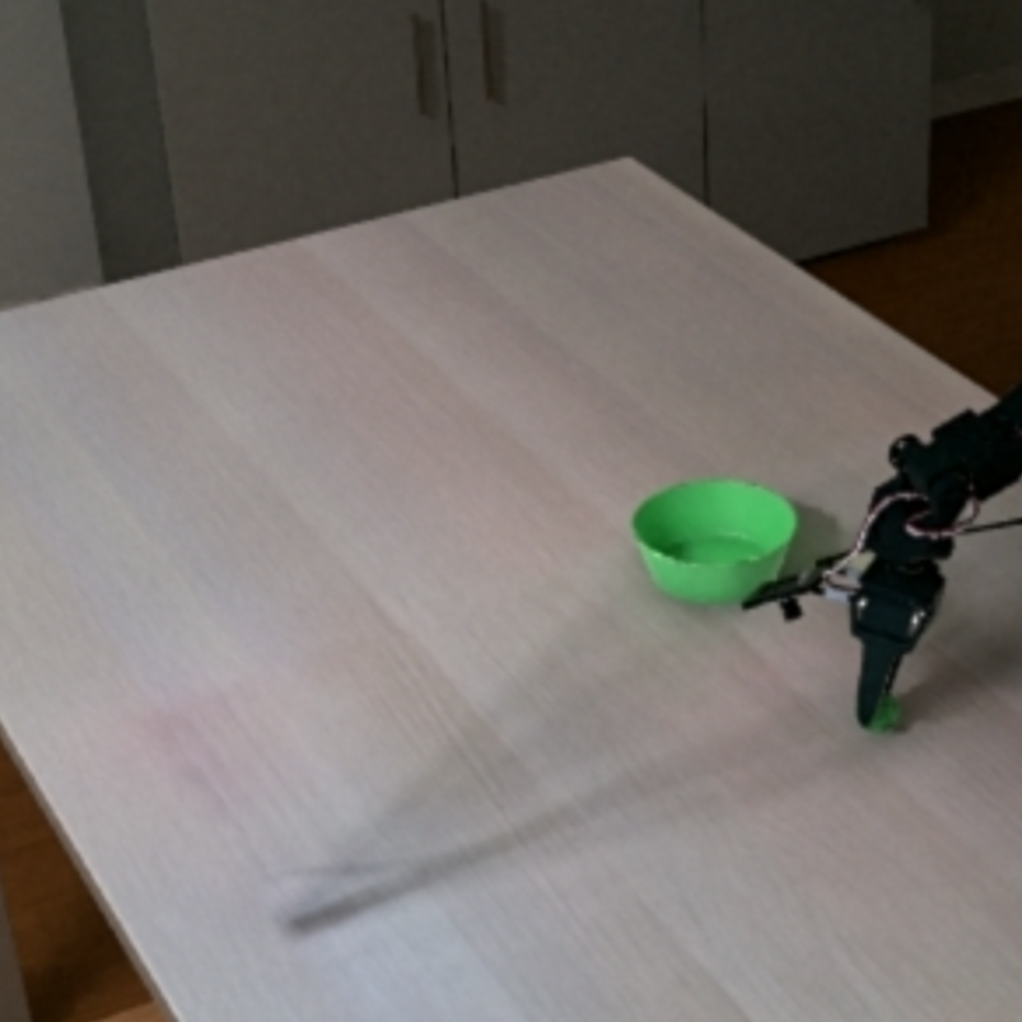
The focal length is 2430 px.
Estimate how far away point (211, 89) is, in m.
3.141
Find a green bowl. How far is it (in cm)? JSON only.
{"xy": [677, 544], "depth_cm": 172.5}
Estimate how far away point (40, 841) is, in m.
2.624
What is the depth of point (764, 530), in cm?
171.7
